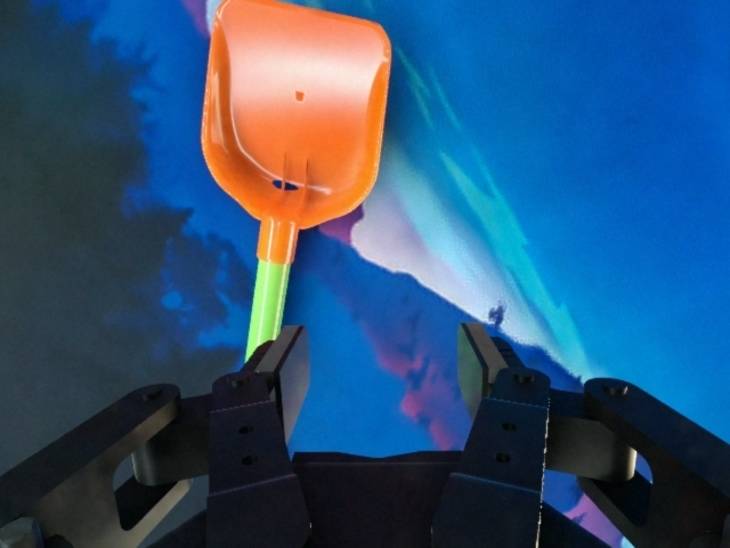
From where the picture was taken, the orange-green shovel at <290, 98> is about 25.9 centimetres away.
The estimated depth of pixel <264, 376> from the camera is 11.2 centimetres.
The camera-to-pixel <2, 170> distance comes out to 29.8 centimetres.
